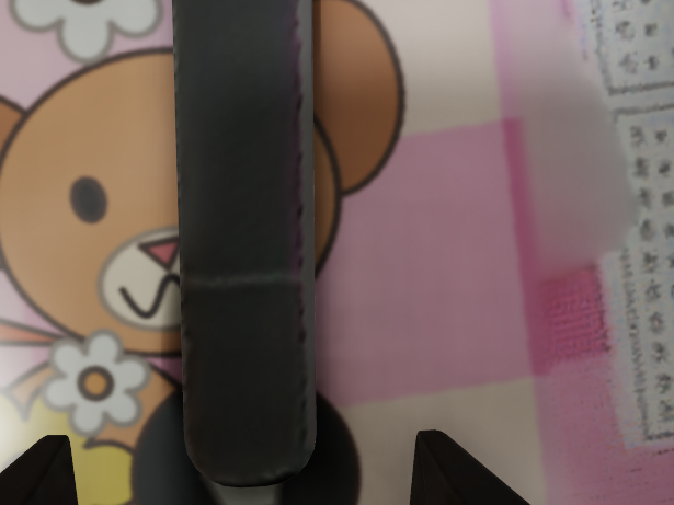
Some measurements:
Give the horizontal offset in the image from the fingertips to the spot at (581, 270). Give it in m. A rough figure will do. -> 0.05 m to the right
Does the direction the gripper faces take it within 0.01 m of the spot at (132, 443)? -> No
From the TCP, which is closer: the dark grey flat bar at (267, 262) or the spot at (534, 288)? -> The dark grey flat bar at (267, 262)
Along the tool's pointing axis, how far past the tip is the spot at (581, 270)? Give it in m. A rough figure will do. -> Approx. 0.03 m
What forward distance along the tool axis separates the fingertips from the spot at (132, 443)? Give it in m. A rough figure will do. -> Approx. 0.03 m
